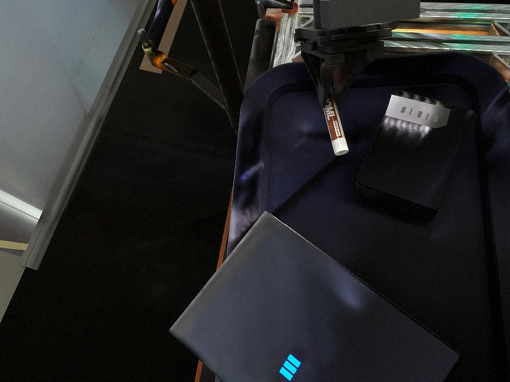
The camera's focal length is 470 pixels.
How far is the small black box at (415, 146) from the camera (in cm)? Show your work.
Real size ≈ 16.2 cm
Edge pixels: (392, 208), (434, 99)
Size in the image = sqrt((434 - 392)^2 + (208 - 99)^2) = 117 px
Distance from the camera = focal length * real size / size in the image = 470 * 16.2 / 117 = 65.1 cm
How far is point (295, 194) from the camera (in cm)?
70.3
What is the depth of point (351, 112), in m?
0.729
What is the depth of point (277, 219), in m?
0.652
